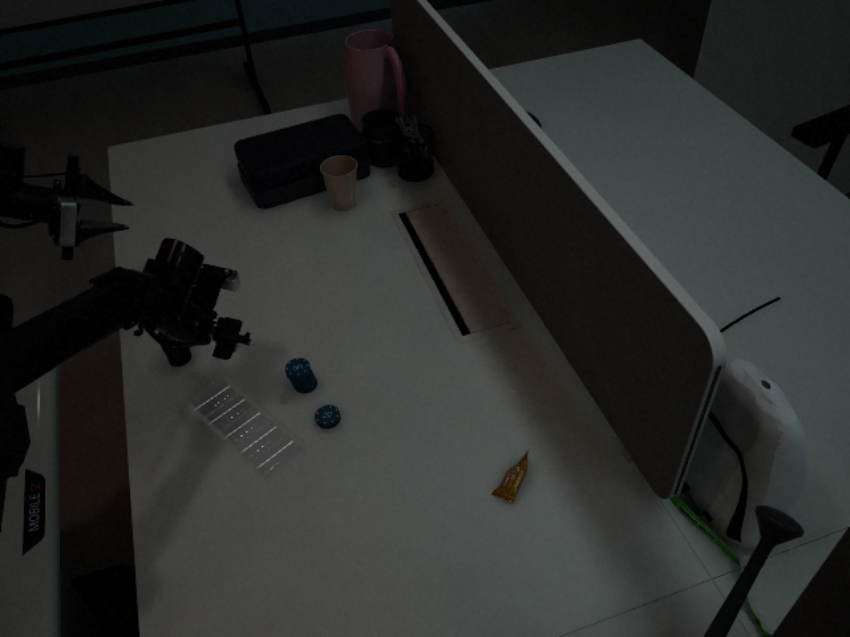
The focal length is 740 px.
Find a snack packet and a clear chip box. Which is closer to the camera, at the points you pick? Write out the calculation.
Snack packet: pixel (511, 487), depth ≈ 103.4 cm
Clear chip box: pixel (254, 427), depth ≈ 114.0 cm
Compare the depths: 103.4 < 114.0
Closer to the camera: snack packet
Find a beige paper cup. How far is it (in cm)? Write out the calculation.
Pixel: (344, 193)
Edges: (338, 155), (338, 211)
Span in the image = 211 - 155 = 56 px
Real span ≈ 11.3 cm
Depth = focal length · real span / span in the image = 740 · 11.3 / 56 = 149.3 cm
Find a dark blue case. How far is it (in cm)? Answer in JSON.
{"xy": [280, 194], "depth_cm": 153.6}
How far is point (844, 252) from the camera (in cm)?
137.6
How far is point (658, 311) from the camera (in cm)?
86.5
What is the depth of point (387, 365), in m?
1.224
